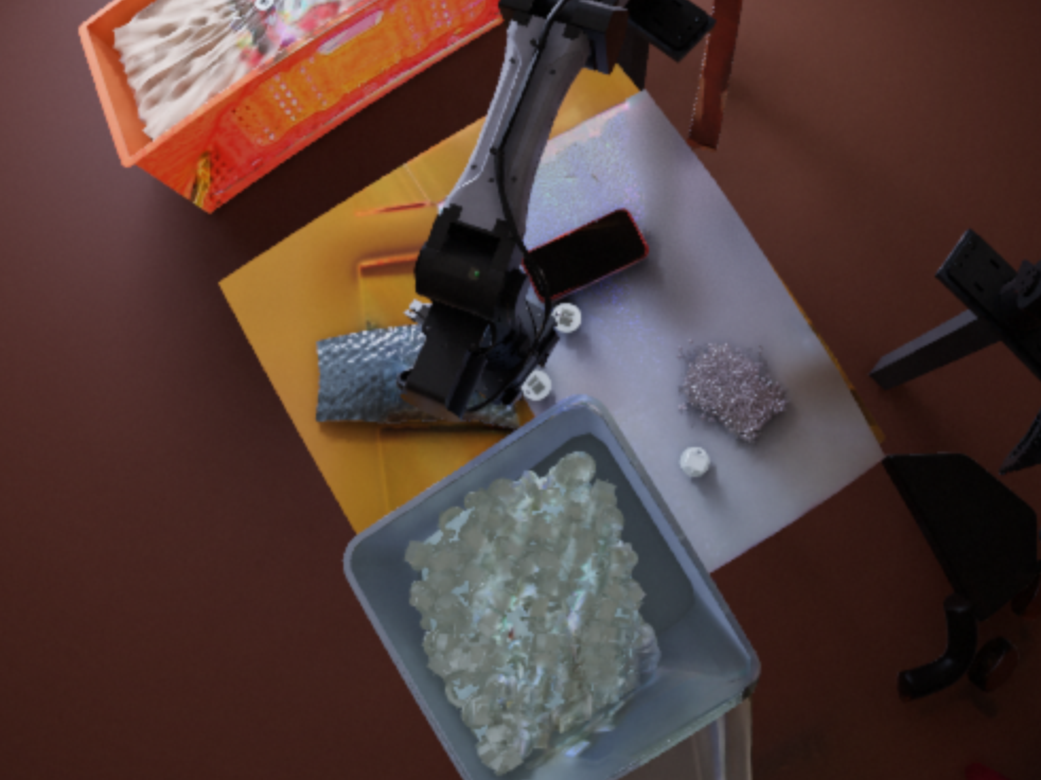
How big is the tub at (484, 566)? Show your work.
Physical size: about 30.0 cm
Edges: (413, 695), (684, 532)
Apparent size = sqrt((684 - 413)^2 + (695 - 532)^2) = 316 px
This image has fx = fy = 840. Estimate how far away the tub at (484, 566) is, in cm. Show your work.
Depth = focal length * physical size / apparent size = 840 * 30.0 / 316 = 79.7 cm
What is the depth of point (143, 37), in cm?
134.3
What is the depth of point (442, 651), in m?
0.801
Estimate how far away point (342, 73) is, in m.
1.397
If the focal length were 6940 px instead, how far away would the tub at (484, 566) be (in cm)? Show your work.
Depth = focal length * physical size / apparent size = 6940 * 30.0 / 316 = 658.9 cm
